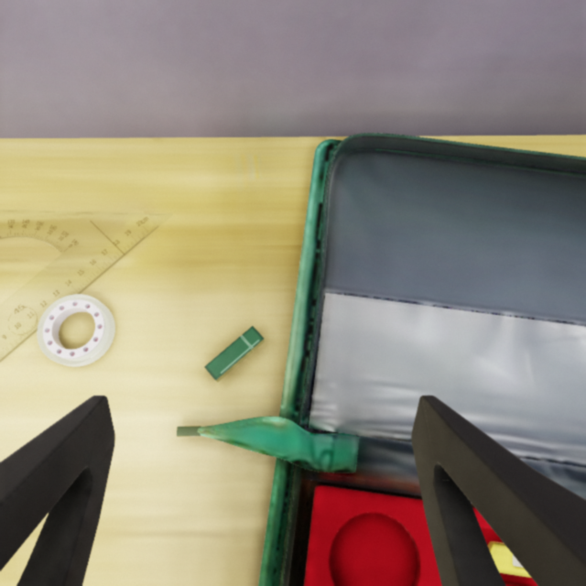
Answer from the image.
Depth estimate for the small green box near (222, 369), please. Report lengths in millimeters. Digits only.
287
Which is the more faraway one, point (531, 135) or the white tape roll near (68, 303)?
point (531, 135)
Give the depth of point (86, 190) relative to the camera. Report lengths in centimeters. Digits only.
33.6
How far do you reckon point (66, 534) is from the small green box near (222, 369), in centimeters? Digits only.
19.8
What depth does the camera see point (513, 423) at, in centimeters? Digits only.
27.2
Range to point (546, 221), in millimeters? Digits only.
286
